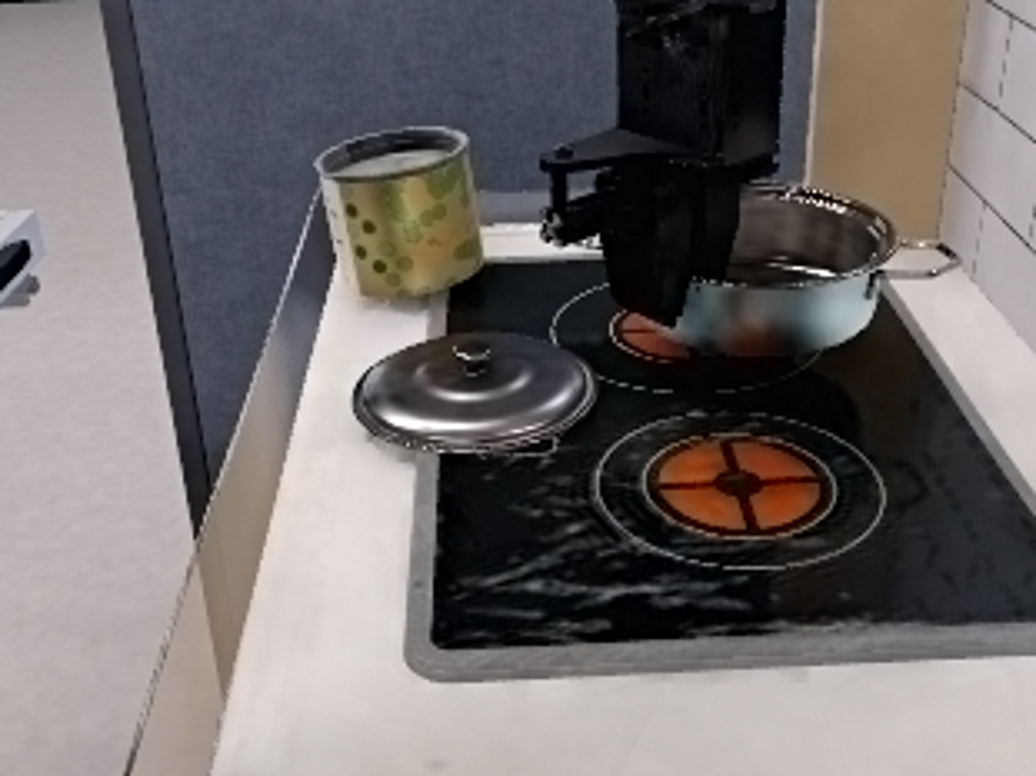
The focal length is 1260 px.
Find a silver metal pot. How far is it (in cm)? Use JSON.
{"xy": [801, 248], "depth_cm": 49.3}
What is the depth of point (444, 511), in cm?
39.5
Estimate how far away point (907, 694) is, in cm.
32.2
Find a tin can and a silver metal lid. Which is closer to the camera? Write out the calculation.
Tin can: at (388, 248), depth ≈ 53.0 cm
Silver metal lid: at (454, 394), depth ≈ 44.3 cm
Comparison: 44.3 < 53.0
Closer: silver metal lid
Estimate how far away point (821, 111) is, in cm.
56.5
